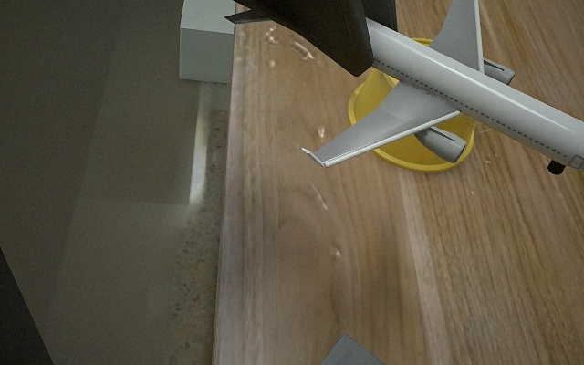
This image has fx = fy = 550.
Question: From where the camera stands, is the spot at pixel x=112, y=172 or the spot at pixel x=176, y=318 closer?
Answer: the spot at pixel x=176, y=318

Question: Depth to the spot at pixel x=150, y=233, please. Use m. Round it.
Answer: 1.3 m

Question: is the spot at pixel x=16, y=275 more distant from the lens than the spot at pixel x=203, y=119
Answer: no

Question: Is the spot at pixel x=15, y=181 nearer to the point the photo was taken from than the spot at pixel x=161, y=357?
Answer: no

